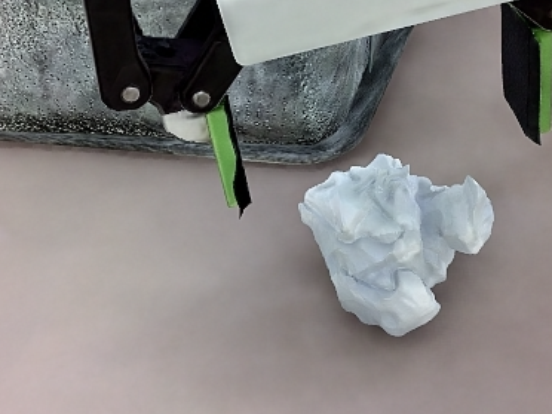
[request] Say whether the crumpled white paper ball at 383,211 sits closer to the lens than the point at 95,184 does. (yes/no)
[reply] yes
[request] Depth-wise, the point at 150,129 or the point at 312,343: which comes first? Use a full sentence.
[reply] Of the point at 150,129 and the point at 312,343, the lower depth value goes to the point at 312,343.
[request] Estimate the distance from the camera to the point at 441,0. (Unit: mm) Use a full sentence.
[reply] The depth of the point at 441,0 is 174 millimetres.
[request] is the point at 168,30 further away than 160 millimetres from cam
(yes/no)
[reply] yes
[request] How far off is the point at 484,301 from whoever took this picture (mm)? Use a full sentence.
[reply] In camera coordinates, the point at 484,301 has a depth of 364 millimetres.
